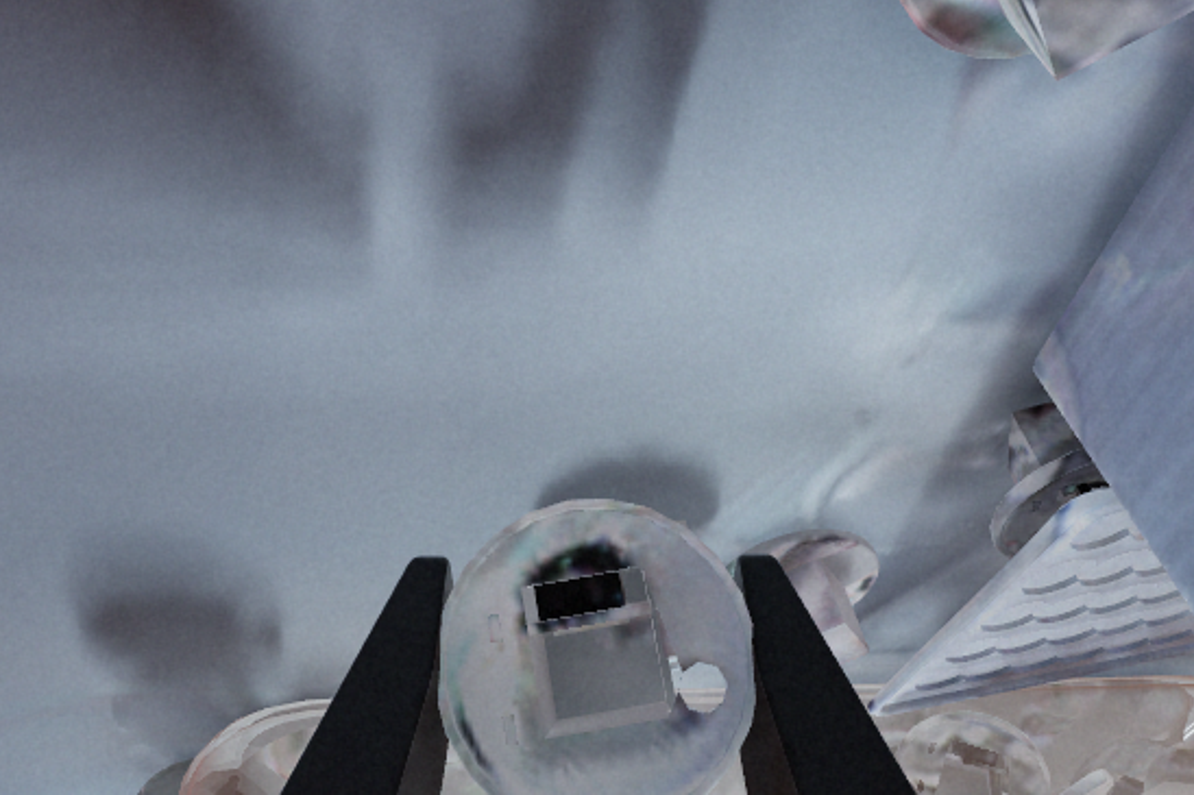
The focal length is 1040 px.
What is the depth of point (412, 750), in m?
0.095
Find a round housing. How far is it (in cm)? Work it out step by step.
Position in the image: (613, 576)
Edges: (440, 646), (751, 646)
Size in pixels = 751 - 440 = 311 px
Physical size ≈ 3.2 cm
Distance = focal length · physical size / size in pixels = 1040 · 3.2 / 311 = 10.7 cm
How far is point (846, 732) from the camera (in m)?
0.095
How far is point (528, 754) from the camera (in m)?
0.104
